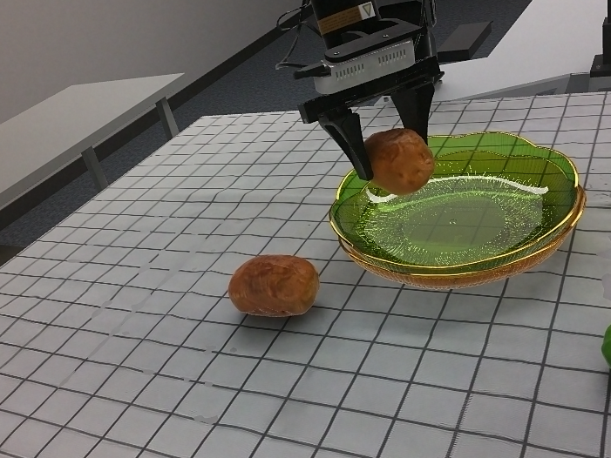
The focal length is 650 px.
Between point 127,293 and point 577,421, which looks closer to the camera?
point 577,421

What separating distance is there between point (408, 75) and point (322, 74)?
14.1 centimetres

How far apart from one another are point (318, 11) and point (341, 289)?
268mm

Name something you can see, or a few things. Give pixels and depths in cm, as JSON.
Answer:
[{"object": "amber clear plate", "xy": [522, 266], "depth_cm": 56.7}, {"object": "orange brown potato", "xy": [393, 158], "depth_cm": 60.3}]

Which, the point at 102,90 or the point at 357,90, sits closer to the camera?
the point at 357,90

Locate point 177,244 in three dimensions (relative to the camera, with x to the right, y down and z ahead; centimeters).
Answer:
(-16.3, 1.9, 82.4)

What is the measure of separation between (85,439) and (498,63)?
2.965 ft

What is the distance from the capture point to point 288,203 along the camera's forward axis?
2.774 ft

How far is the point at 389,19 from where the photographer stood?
1.904ft

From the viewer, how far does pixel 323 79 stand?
529 mm

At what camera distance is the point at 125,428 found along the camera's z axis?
1.812 ft

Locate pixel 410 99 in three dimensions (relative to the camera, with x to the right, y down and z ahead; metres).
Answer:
(0.102, -0.125, 0.629)

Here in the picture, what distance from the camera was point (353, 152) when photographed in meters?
0.64

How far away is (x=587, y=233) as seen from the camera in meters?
0.64

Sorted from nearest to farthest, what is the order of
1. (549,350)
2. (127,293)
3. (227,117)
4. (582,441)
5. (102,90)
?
(582,441) < (549,350) < (127,293) < (227,117) < (102,90)

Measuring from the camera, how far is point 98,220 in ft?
3.10

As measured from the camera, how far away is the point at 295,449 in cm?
48.9

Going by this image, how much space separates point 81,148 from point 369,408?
3.649 ft
